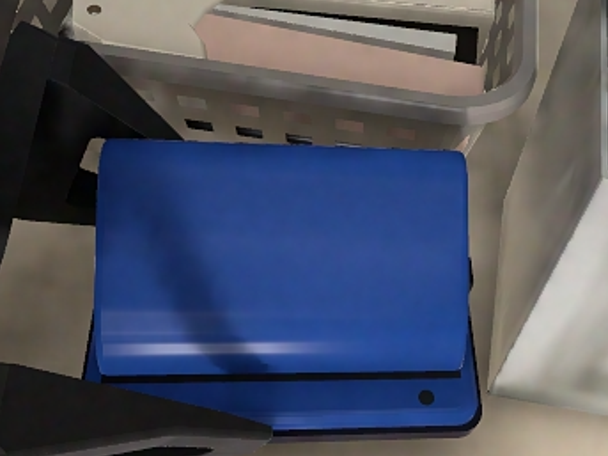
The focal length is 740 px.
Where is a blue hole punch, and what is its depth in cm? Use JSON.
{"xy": [265, 258], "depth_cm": 20.6}
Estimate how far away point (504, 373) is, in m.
0.25
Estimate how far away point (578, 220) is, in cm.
17.7
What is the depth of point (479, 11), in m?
0.28
